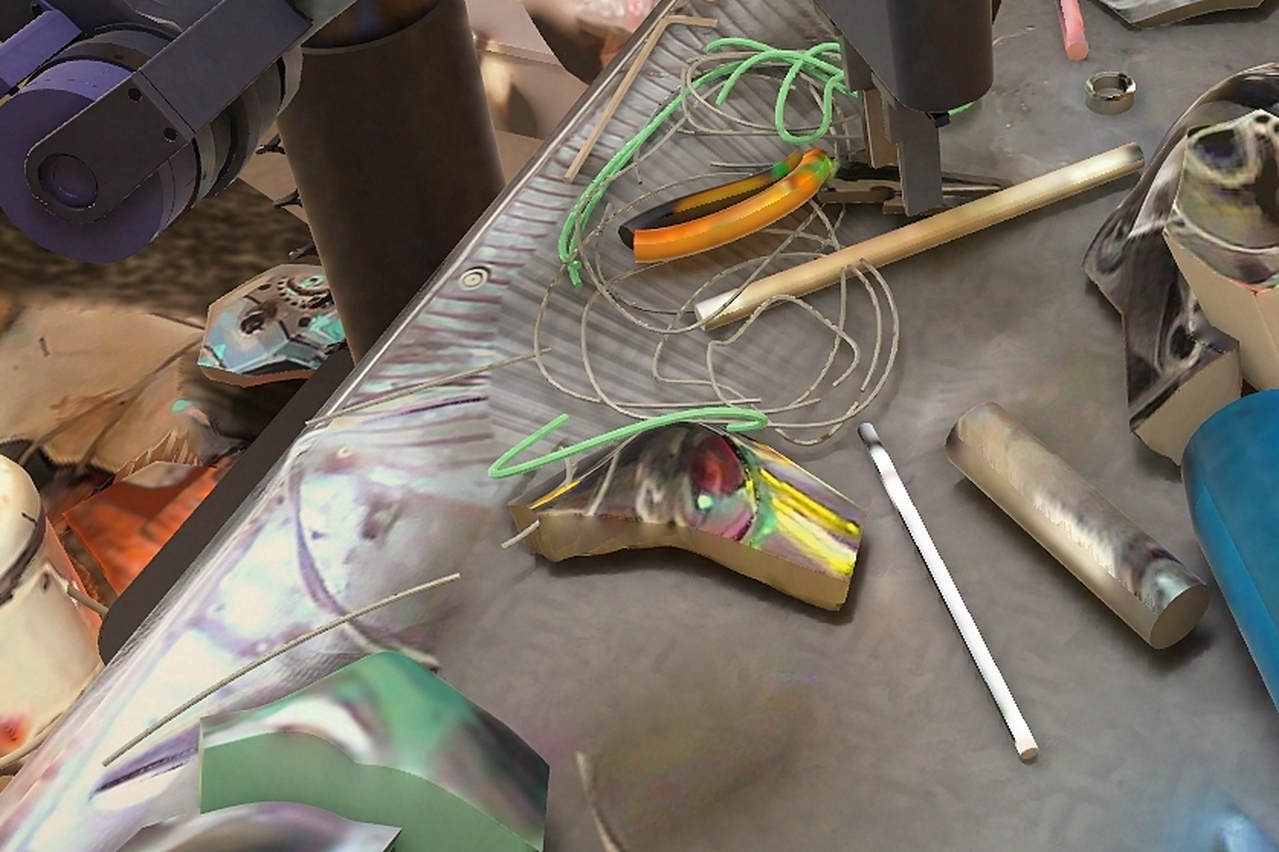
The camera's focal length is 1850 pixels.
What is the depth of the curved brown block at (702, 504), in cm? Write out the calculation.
Real span ≈ 15.1 cm
Edge pixels: (550, 477), (862, 533)
Span in pixels = √((862 − 550)² + (533 − 477)²) = 317 px
Distance from the camera = focal length × real span ÷ span in pixels = 1850 × 15.1 ÷ 317 = 88.1 cm
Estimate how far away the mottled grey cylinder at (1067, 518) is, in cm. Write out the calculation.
Real span ≈ 13.8 cm
Edge pixels: (957, 423), (1193, 627)
Span in pixels = √((1193 − 957)² + (627 − 423)²) = 312 px
Distance from the camera = focal length × real span ÷ span in pixels = 1850 × 13.8 ÷ 312 = 81.8 cm
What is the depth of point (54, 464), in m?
2.194
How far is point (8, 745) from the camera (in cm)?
192.6
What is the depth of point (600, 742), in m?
0.772
